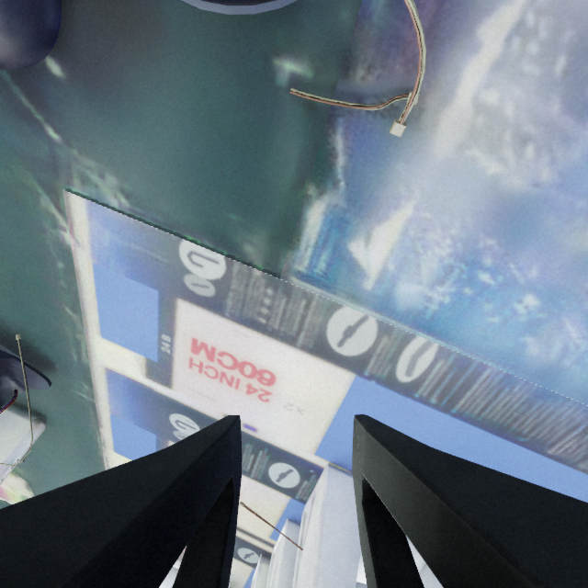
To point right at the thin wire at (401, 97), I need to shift 4 centimetres right and 9 centimetres up.
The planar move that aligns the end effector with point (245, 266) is 3 centimetres left and 0 centimetres up.
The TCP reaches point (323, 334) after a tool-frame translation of 2 centimetres right, 4 centimetres down and 18 centimetres forward.
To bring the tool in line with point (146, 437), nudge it left.
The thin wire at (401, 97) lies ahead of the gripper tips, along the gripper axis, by 10 centimetres.
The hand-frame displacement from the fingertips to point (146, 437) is 15 centimetres left, 20 centimetres down and 31 centimetres forward.
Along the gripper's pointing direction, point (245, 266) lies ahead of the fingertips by 17 centimetres.
